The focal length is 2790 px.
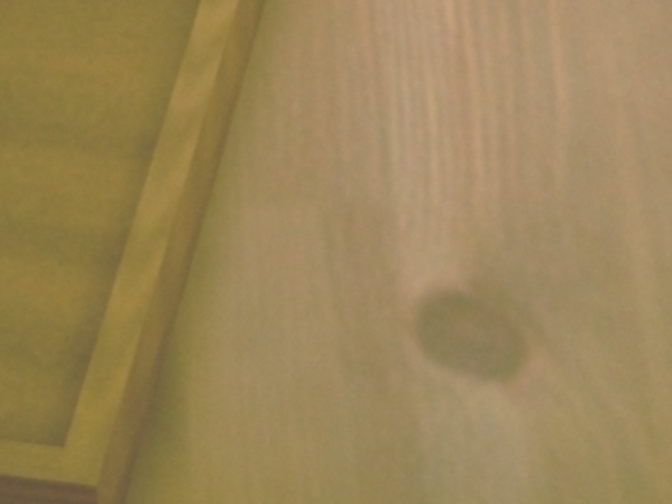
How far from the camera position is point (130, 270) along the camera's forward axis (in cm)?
55.4

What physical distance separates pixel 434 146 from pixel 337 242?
0.036 m

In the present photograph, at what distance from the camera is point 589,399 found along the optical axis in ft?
1.843

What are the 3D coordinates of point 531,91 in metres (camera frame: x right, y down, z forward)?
(0.044, -0.036, 0.626)

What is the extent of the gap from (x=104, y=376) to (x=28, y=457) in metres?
0.024

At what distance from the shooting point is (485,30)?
640 mm

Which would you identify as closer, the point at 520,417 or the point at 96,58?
the point at 520,417

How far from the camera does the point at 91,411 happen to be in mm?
528

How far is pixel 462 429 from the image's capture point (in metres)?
0.557

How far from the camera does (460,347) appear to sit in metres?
0.572

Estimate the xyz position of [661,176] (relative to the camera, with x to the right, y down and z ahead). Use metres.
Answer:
(0.071, -0.016, 0.606)

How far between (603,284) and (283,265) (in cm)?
6.7

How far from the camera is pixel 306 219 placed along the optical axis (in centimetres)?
59.8

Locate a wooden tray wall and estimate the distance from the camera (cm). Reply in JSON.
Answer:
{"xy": [211, 66], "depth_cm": 59.6}

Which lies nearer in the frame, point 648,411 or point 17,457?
point 17,457

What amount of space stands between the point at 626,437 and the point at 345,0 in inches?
5.69

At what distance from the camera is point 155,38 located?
0.628 meters

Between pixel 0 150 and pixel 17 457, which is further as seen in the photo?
pixel 0 150
